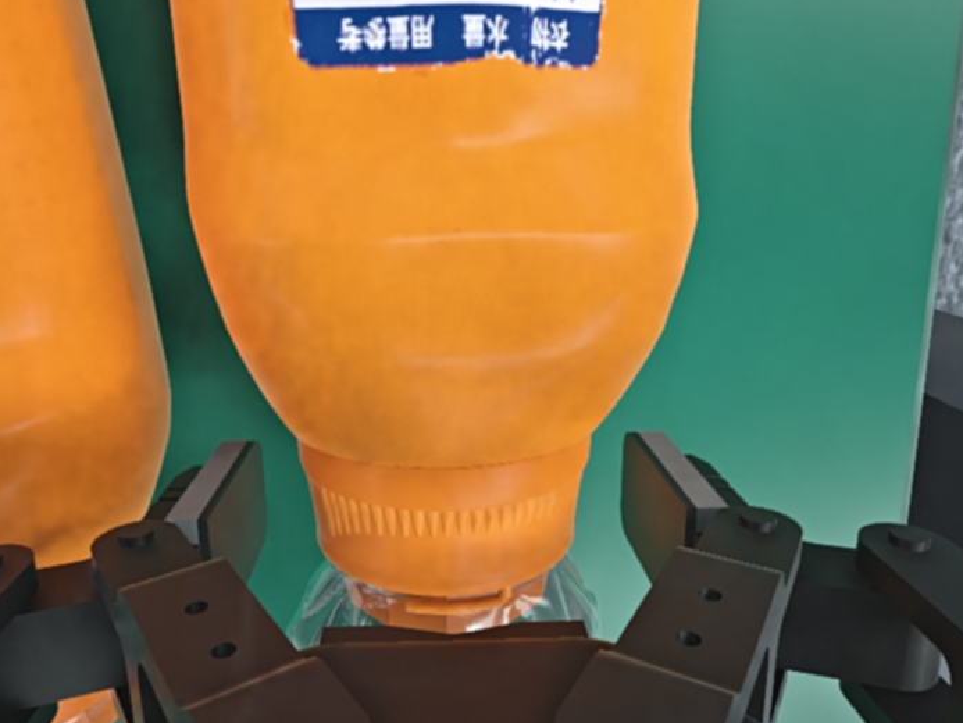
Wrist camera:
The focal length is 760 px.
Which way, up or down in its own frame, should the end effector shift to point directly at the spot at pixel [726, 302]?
Up.
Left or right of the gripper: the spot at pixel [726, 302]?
Right.
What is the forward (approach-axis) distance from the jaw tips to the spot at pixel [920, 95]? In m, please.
Approximately 0.031 meters.
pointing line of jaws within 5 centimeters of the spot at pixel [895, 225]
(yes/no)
No.
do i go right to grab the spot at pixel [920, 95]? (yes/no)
Yes.
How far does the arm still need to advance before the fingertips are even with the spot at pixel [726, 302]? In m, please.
Approximately 0.031 meters.
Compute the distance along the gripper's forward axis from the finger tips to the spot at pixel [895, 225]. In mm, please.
Approximately 31 millimeters.
